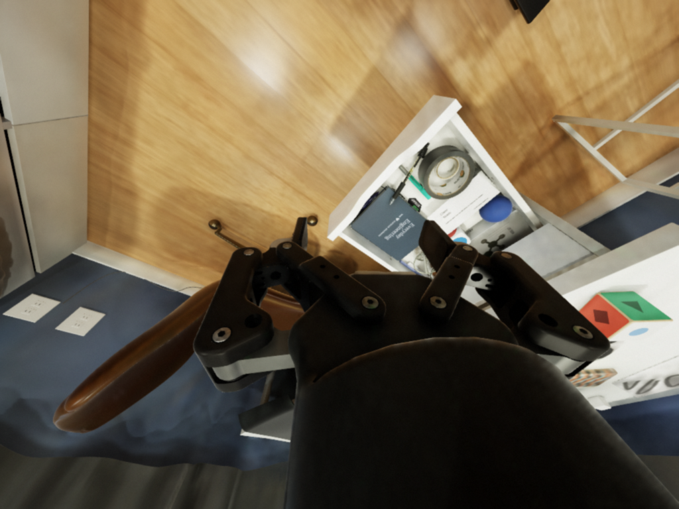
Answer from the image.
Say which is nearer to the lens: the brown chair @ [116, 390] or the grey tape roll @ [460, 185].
The grey tape roll, it seems.
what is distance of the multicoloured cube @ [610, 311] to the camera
It's roughly 33.1 centimetres from the lens.
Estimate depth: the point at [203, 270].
I'd estimate 138.1 centimetres.
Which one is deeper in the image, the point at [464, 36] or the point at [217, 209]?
Looks like the point at [217, 209].
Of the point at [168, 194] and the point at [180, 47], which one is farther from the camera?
It's the point at [168, 194].
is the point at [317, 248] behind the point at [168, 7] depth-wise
Yes
